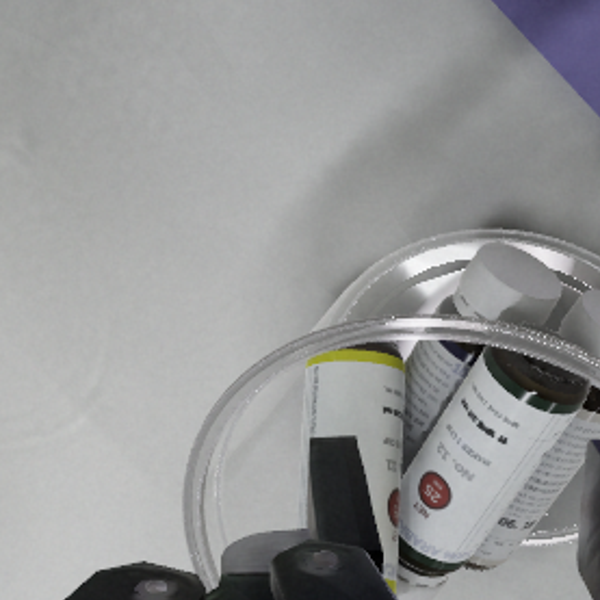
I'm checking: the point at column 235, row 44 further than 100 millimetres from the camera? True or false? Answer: true
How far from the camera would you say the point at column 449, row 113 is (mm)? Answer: 268 millimetres
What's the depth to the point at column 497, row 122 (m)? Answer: 0.266 metres
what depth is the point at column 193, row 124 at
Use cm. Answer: 28.8 centimetres
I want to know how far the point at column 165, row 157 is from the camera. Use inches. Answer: 11.6 inches
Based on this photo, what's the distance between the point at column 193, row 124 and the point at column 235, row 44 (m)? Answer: 0.024 metres
